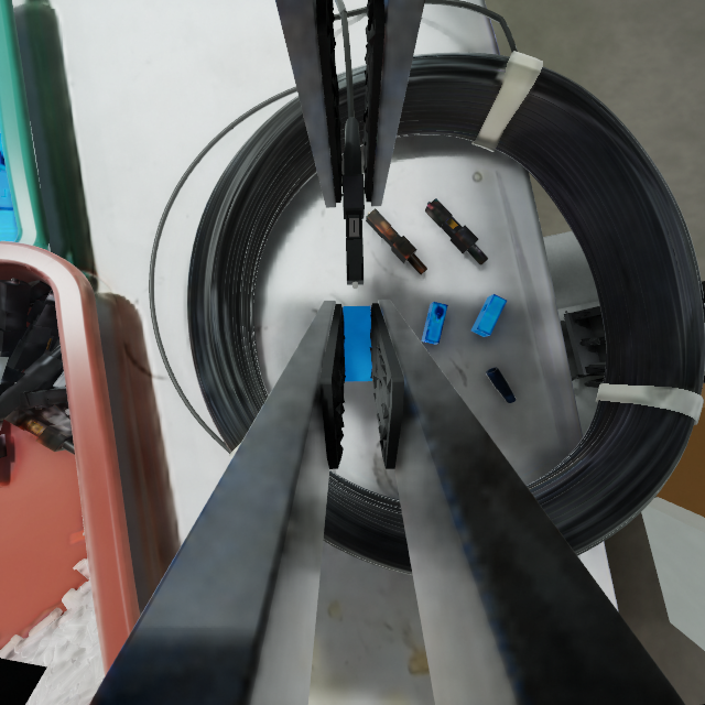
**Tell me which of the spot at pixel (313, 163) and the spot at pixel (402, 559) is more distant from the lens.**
The spot at pixel (313, 163) is further.

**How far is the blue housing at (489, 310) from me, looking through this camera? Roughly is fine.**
It's about 15 centimetres away.

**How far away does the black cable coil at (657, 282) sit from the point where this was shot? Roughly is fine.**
I'd estimate 12 centimetres.

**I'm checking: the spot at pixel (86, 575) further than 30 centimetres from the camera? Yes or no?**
No

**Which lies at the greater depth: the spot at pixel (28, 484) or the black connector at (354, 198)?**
The spot at pixel (28, 484) lies farther out.

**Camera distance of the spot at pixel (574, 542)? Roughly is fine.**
Around 11 centimetres.

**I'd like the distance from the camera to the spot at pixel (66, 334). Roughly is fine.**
Around 12 centimetres.

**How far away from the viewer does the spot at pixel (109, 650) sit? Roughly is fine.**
11 centimetres, roughly.

